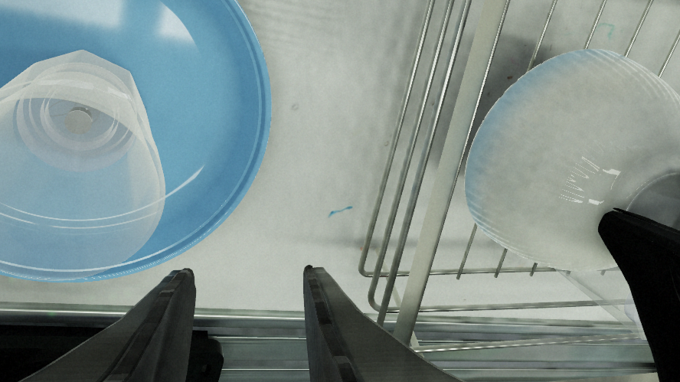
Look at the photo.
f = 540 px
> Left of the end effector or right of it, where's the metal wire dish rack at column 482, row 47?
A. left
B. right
B.
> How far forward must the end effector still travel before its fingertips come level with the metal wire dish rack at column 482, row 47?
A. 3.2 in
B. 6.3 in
A.
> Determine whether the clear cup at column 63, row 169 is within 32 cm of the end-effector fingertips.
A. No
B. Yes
B.
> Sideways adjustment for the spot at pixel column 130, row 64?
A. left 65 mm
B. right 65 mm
A.
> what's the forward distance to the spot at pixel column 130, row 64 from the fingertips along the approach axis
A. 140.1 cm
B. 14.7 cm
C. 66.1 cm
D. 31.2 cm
B.
